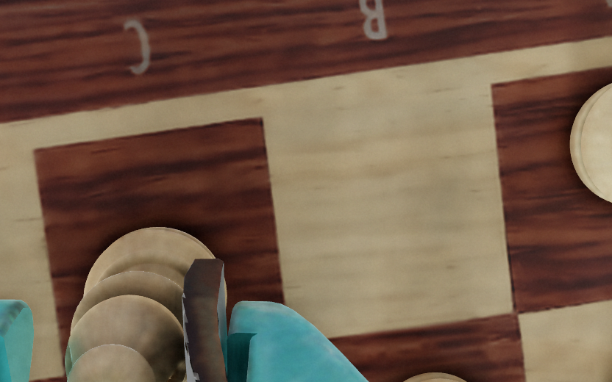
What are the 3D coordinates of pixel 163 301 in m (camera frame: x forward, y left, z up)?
(0.093, 0.014, -0.011)

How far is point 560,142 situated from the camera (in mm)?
126

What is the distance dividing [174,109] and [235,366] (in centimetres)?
5.0

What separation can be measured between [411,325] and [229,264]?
0.03 m

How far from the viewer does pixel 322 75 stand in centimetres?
12.3

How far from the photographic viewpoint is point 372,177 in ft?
0.41

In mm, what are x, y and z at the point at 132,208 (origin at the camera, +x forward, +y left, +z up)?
(122, 23, -2)

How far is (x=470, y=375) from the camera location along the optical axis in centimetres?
12.7

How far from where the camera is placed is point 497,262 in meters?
0.13

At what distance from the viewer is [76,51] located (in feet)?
0.40

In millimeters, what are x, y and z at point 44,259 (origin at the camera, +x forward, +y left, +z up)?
(122, 35, -9)

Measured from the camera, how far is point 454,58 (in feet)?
0.41

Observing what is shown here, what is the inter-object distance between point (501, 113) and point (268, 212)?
3.3cm

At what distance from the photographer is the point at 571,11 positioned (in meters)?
0.12

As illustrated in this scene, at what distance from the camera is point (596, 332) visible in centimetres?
12.8

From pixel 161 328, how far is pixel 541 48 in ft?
0.22

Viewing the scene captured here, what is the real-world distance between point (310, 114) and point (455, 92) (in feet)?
0.06

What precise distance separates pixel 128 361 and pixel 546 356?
0.07m
